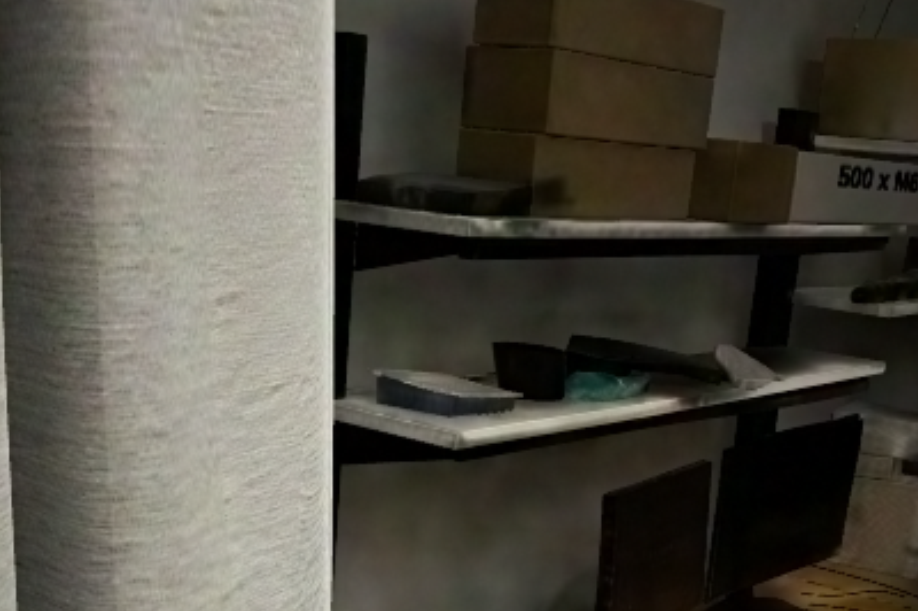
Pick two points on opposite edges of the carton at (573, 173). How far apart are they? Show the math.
True size ~ 13.2 cm
Endpoints: (570, 218), (577, 137)
Apparent size = sqrt((577 - 570)**2 + (218 - 137)**2) = 81 px
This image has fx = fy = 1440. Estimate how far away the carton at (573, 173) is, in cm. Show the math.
Distance = focal length * true size / apparent size = 1440 * 13.2 / 81 = 234.7 cm
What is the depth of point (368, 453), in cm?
239.3
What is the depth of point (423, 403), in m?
2.35
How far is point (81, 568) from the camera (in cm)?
62.6
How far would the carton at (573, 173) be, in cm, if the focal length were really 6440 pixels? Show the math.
Distance = focal length * true size / apparent size = 6440 * 13.2 / 81 = 1049.5 cm
